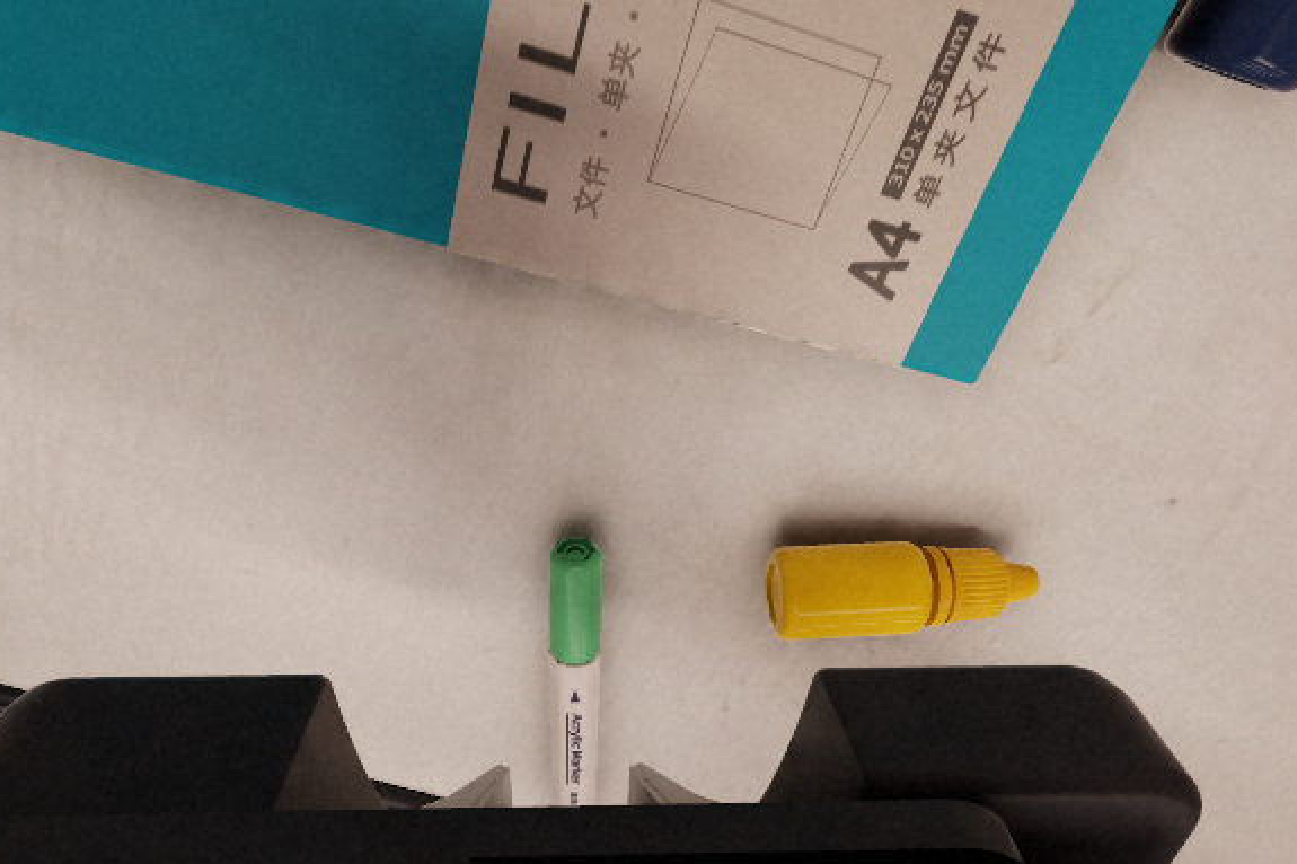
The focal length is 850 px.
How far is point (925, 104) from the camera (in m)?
0.125
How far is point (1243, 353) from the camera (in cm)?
17.3
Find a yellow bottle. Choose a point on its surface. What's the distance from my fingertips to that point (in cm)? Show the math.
Where the fingertips would meet: pixel (569, 785), depth ≈ 16.4 cm
Yellow bottle: pixel (865, 578), depth ≈ 18.5 cm
Forward = object depth − fingertip depth = 18.5 − 16.4 = 2.1 cm
Right of the fingertips ≈ 6.4 cm
Down from the fingertips ≈ -3.9 cm
Total distance = √(forward² + right² + down²) = √(2.1² + 6.4² + (-3.9)²) = 7.8 cm
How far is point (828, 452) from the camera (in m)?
0.184
